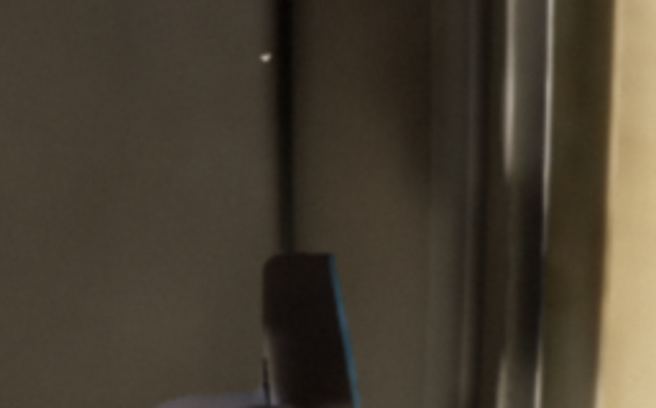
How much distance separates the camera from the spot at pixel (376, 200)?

8.1 in.

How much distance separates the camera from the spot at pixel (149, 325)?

8.5 in.

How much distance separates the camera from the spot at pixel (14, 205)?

8.5 in.

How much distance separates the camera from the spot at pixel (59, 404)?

8.9 in.

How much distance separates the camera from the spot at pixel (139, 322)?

8.5 in.

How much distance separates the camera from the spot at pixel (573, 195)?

6.0 in.

